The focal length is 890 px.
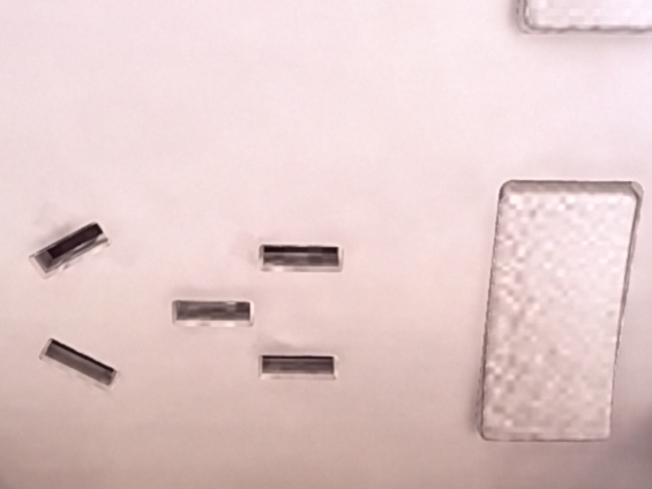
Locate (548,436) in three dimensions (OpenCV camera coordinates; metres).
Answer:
(0.023, 0.020, 0.098)

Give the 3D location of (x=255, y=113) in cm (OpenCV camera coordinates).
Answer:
(-0.7, -1.3, 8.4)

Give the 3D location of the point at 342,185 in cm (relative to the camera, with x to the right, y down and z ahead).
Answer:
(0.2, -0.6, 8.8)

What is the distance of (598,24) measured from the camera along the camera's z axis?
0.261 feet

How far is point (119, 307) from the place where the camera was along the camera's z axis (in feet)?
0.303

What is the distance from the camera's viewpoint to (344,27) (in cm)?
8.1

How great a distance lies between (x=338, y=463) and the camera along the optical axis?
10.2cm

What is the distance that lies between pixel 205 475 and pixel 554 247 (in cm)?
4.6

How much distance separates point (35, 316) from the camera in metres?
0.092

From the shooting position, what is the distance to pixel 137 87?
0.083m

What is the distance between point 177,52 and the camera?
0.267ft

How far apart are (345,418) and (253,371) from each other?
0.038 ft

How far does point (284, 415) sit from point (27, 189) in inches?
1.45

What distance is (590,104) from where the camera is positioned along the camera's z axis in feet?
0.281

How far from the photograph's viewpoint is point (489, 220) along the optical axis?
3.55 inches

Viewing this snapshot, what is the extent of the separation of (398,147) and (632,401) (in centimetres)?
3.9

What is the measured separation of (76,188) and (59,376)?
22 millimetres
